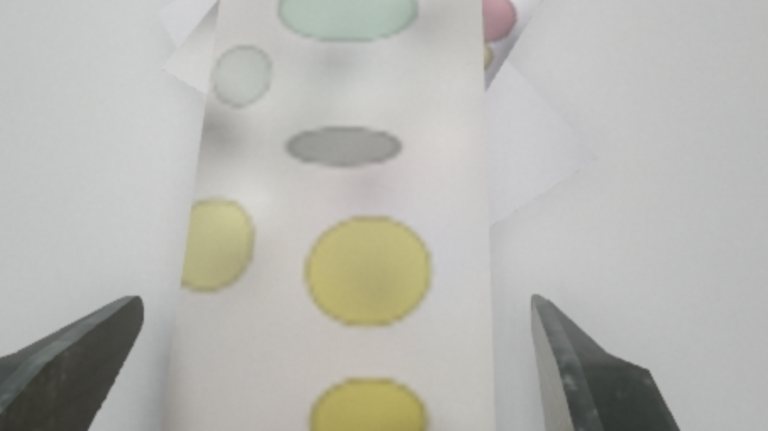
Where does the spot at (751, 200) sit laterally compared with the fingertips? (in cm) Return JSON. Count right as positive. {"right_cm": 10.3}
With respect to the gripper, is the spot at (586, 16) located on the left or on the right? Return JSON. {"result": "right"}
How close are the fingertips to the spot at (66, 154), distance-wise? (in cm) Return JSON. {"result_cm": 8.3}
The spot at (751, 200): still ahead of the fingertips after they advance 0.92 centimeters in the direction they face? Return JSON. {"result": true}
